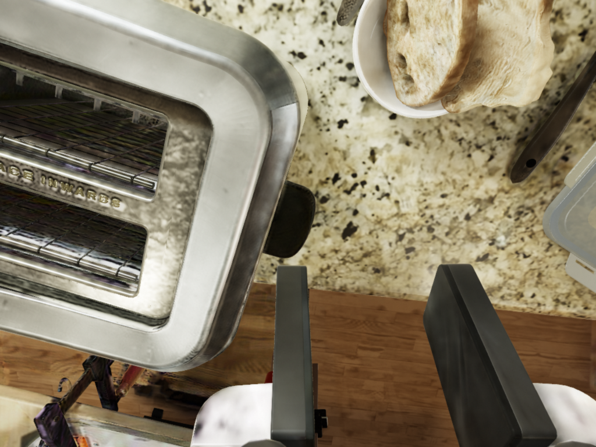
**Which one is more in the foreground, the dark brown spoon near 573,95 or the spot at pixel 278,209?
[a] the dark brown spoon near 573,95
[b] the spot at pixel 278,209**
[b]

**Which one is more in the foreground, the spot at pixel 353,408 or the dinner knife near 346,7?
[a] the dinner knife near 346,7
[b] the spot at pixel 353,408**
[a]

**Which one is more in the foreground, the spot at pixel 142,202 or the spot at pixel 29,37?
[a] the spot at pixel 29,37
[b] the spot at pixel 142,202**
[a]

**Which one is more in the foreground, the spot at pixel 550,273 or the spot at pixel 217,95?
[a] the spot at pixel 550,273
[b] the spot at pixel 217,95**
[b]

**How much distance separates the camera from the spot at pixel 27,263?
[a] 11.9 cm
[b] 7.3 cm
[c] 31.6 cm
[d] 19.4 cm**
[d]

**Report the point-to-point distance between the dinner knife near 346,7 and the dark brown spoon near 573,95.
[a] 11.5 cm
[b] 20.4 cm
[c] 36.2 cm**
[b]

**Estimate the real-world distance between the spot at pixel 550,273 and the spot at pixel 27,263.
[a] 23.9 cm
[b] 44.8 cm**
[b]

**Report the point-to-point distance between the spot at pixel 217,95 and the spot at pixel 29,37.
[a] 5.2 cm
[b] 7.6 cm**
[b]

